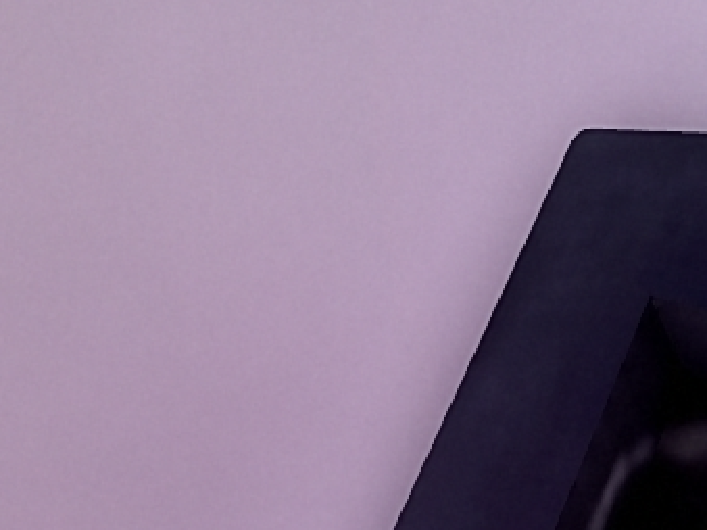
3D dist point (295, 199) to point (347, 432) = 4.4 cm
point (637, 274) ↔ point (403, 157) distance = 6.8 cm
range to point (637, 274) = 16.9 cm
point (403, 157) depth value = 22.9 cm
